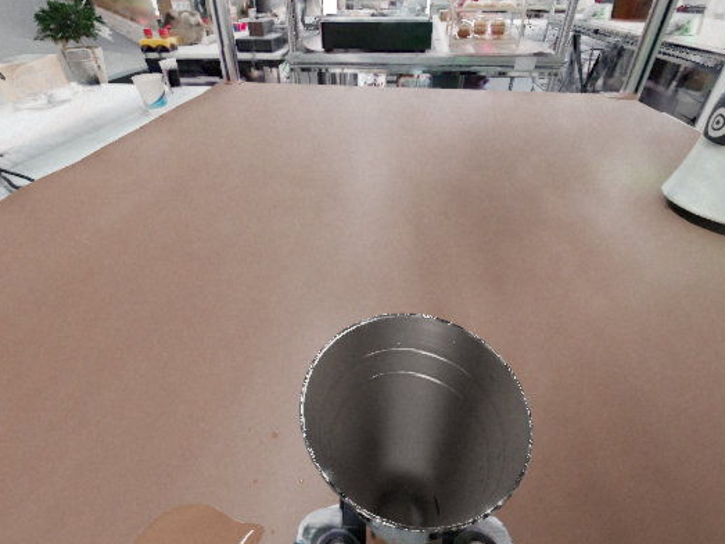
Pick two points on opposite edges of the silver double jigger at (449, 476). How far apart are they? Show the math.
Real size ≈ 3.5 cm
Endpoints: (349, 507), (532, 451)
Size in pixels = √((532 - 349)² + (507 - 451)²) = 191 px
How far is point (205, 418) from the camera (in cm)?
27.4
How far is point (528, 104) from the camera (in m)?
0.980
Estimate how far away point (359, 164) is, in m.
0.657
